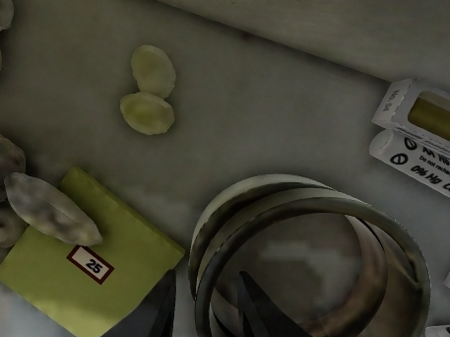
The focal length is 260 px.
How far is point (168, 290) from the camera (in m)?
0.086
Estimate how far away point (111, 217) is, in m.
0.130
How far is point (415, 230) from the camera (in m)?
0.133
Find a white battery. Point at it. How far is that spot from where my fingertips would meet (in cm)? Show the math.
Where the fingertips would meet: pixel (207, 283), depth ≈ 10.9 cm
White battery: pixel (407, 152), depth ≈ 11.3 cm
Forward = object depth - fingertip depth = 11.3 - 10.9 = 0.4 cm
Right of the fingertips ≈ 8.8 cm
Down from the fingertips ≈ -5.5 cm
Total distance = √(forward² + right² + down²) = √(0.4² + 8.8² + (-5.5)²) = 10.4 cm
